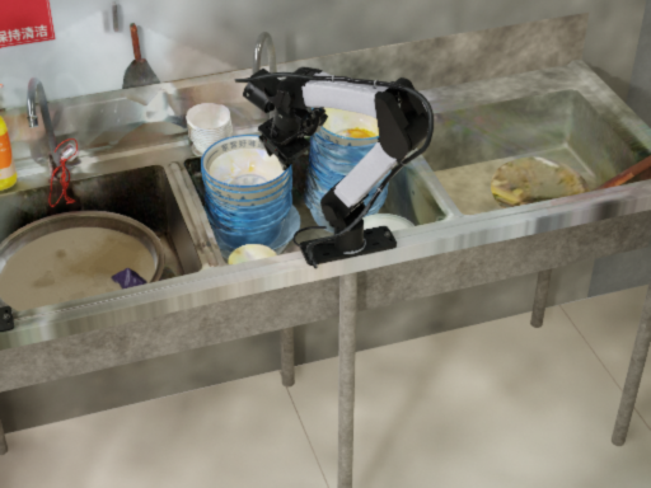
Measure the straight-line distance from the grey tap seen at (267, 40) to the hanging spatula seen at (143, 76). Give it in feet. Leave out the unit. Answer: 1.0
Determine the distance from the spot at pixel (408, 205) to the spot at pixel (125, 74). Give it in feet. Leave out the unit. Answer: 2.4
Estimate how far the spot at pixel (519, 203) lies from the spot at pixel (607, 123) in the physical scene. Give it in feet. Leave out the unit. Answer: 1.0
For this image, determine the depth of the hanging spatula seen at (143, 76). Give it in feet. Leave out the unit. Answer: 8.7
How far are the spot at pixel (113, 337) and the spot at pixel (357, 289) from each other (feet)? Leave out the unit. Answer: 1.8
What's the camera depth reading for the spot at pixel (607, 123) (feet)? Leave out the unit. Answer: 9.3
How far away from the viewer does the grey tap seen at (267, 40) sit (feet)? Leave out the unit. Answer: 8.4
